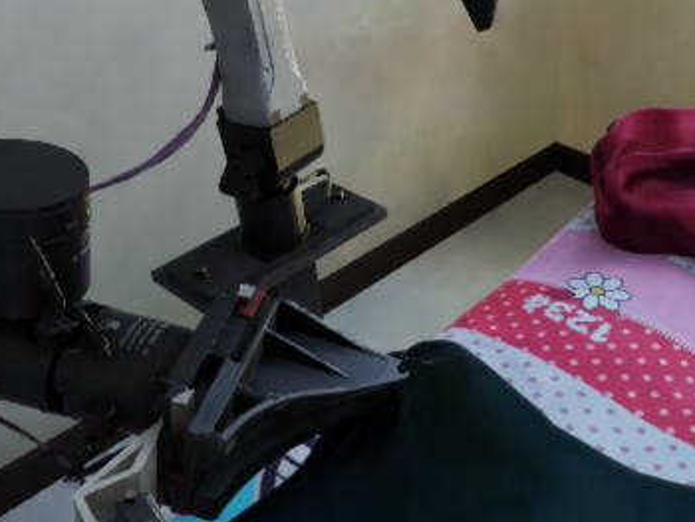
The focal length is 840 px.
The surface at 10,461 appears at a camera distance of 1.29 meters.
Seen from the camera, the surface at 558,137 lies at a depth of 1.92 meters.
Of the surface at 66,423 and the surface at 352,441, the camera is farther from the surface at 66,423.
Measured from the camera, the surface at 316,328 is 0.45 meters away.
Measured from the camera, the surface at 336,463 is 0.44 meters away.
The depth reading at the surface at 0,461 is 1.28 meters.
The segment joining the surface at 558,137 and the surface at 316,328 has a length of 1.59 meters.
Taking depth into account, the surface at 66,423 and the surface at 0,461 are 0.10 meters apart.
